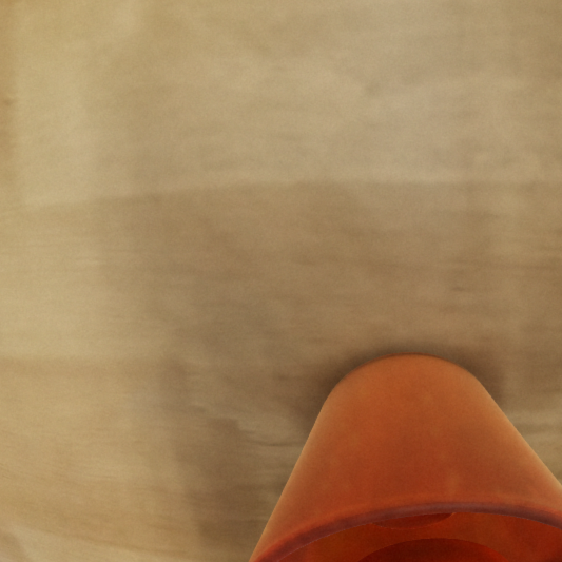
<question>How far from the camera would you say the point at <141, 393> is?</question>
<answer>168 mm</answer>
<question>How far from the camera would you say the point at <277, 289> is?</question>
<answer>147 mm</answer>
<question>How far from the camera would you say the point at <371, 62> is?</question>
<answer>125 mm</answer>
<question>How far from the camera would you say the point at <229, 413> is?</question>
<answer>162 mm</answer>
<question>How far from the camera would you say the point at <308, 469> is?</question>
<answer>92 mm</answer>
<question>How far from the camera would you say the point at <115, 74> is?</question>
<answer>141 mm</answer>
